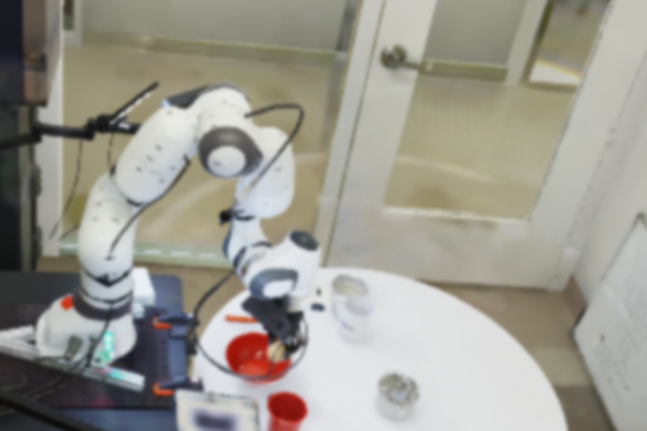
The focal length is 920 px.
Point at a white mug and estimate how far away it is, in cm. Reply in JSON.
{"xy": [348, 329], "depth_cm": 234.5}
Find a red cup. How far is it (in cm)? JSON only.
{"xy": [291, 411], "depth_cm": 212.8}
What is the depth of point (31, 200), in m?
3.257
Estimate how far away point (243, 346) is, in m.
2.282
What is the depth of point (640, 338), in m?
3.112
